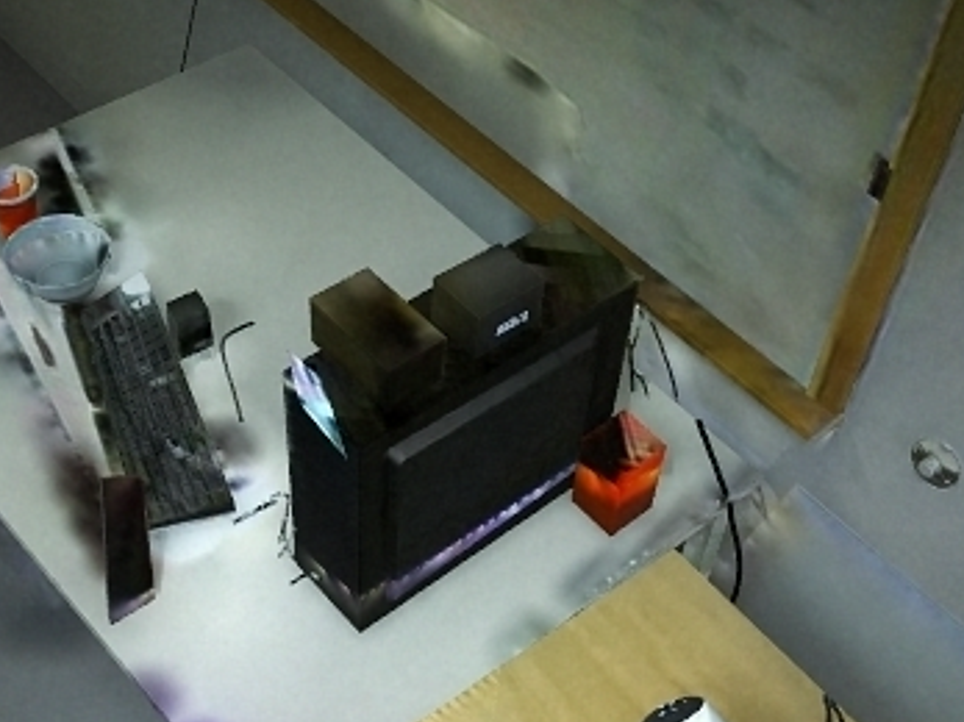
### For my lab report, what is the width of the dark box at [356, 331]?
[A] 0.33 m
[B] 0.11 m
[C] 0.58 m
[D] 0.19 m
B

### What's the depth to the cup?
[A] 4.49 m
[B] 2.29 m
B

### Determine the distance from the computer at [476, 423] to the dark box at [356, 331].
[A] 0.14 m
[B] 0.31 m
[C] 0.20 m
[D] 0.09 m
C

